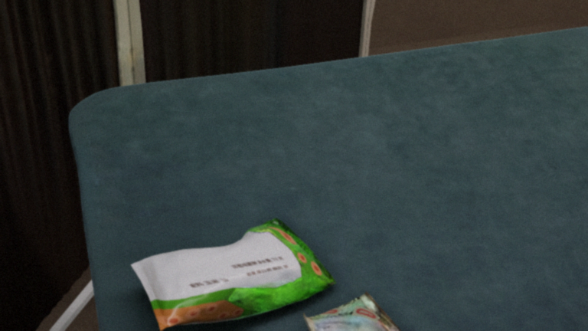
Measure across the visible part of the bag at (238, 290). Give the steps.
Actual size ≈ 7.0 cm
Edges: (225, 246), (246, 317)
Apparent size = √((246 − 225)² + (317 − 246)²) = 74 px
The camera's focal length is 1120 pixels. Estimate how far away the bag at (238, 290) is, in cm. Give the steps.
Distance from the camera = focal length × actual size ÷ apparent size = 1120 × 7.0 ÷ 74 = 105.9 cm
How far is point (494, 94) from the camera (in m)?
1.302
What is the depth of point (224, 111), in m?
1.270
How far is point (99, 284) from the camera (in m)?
1.092
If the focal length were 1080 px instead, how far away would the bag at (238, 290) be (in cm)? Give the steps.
Distance from the camera = focal length × actual size ÷ apparent size = 1080 × 7.0 ÷ 74 = 102.2 cm
